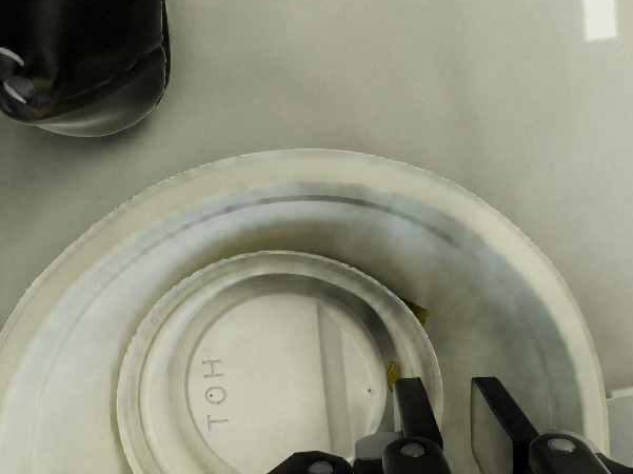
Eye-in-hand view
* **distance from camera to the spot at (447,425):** 0.201m
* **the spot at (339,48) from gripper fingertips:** 0.111m
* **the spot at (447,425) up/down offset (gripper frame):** 0.021m down
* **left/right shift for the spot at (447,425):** 0.007m to the right
